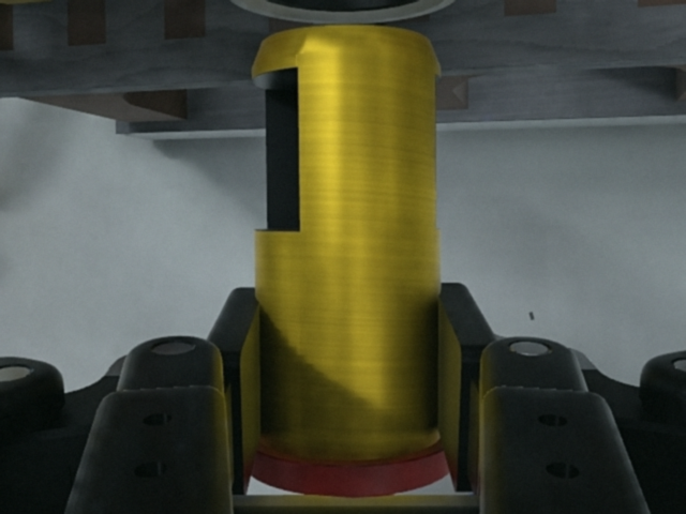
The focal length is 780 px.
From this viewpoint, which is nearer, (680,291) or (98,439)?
(98,439)

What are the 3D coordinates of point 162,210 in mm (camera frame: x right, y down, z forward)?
(-69, -18, 300)

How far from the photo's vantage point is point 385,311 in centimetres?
12.1

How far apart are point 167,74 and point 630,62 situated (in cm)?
9.8

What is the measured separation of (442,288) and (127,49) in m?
0.096

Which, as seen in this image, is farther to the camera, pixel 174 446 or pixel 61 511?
pixel 61 511

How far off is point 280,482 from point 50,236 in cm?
22.3

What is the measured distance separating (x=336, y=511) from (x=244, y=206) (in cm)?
23.0

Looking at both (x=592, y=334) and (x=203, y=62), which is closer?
(x=203, y=62)

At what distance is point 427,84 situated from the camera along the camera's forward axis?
0.124 meters

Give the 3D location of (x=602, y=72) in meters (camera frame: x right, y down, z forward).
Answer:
(0.077, -0.055, 0.233)

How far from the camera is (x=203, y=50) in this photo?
0.174 m

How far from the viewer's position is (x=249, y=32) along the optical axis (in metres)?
0.171

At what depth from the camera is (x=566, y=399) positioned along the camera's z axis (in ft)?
0.238

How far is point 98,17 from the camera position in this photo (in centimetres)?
18.1

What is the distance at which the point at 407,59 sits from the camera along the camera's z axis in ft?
0.396

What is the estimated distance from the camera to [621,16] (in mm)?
150

